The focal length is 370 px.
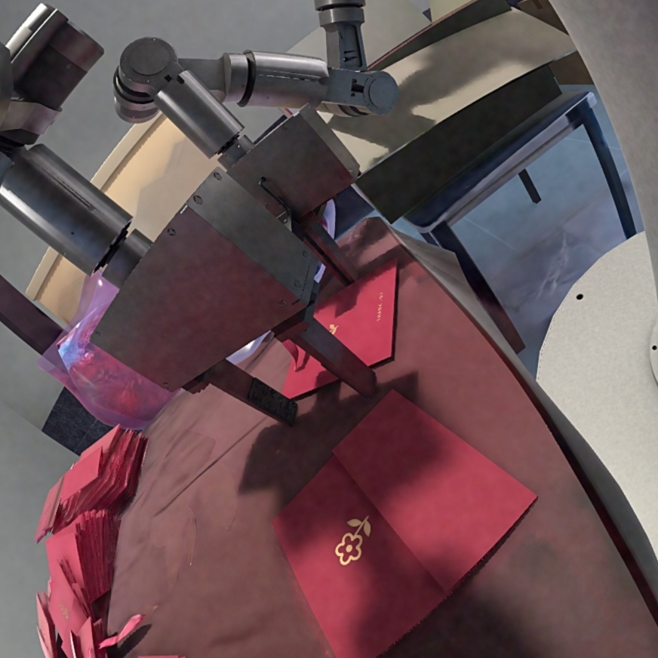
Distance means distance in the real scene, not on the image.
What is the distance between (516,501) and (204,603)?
266 millimetres

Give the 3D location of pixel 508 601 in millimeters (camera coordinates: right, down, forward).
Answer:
(77, 117, 117)

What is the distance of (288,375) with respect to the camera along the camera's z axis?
1.240 ft

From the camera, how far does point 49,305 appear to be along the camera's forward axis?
30.31 inches

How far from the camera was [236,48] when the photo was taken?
1518 millimetres

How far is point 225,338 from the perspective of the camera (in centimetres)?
22.5

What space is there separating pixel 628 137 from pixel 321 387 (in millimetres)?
313

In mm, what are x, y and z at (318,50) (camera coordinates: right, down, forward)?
(-40, -759, 822)

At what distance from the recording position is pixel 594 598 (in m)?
0.09

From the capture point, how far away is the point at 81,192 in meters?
0.17

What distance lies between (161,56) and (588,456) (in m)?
0.45

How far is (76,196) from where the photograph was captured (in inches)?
6.80

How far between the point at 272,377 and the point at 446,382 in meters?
0.23

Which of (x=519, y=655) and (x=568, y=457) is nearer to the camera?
(x=519, y=655)

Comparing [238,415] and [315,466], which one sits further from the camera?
[238,415]

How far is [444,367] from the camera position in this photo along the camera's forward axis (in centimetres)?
24.1

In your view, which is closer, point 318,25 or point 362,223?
point 362,223
